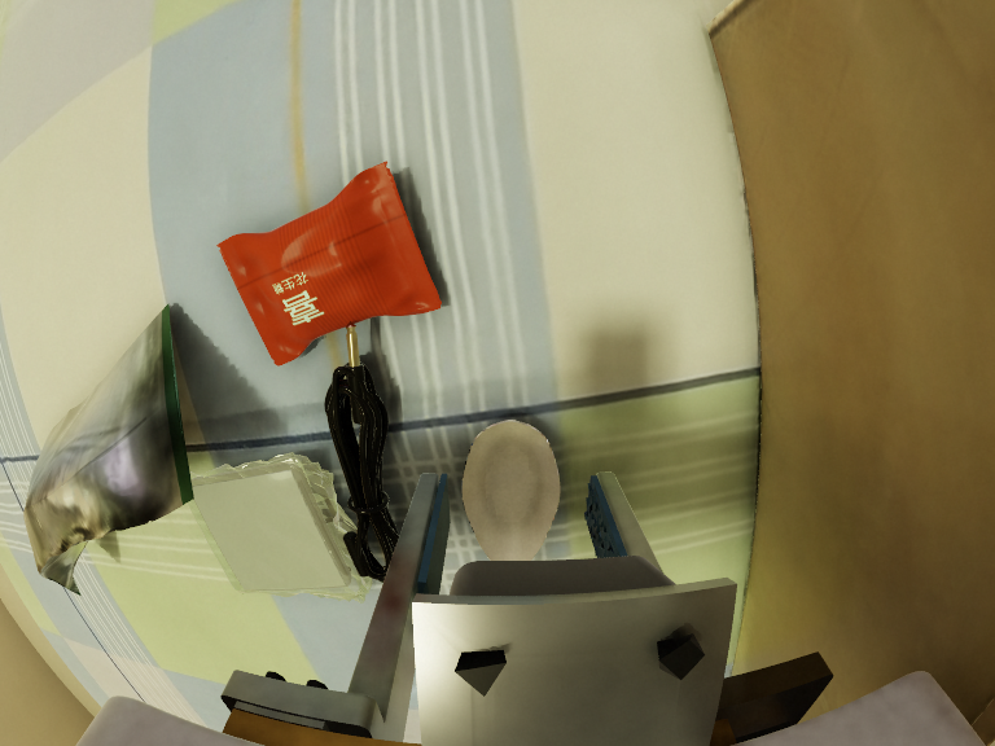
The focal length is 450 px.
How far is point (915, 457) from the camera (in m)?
0.07
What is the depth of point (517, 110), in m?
0.12
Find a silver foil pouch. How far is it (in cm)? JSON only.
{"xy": [96, 492], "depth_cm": 10.2}
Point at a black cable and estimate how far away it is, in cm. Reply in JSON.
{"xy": [369, 447], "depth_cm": 14.2}
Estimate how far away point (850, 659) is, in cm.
8.7
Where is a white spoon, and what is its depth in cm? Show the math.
Location: (491, 497)
Edge pixels: (461, 490), (559, 490)
Size in the image = 559 − 461 = 98 px
Actual size ≈ 3.4 cm
Depth = focal length × actual size / size in the image = 450 × 3.4 / 98 = 15.6 cm
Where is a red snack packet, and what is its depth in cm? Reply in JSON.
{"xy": [315, 258], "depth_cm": 12.1}
